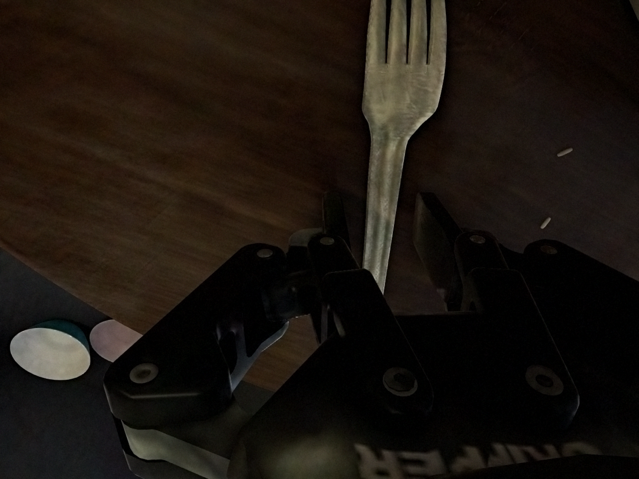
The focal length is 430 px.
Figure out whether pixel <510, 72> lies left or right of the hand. Right
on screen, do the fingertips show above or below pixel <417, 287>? Above
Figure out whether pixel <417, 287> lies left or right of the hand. Right
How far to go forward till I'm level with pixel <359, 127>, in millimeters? About 6 mm
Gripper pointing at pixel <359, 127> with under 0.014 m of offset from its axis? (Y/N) N
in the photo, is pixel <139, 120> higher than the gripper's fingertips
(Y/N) Y
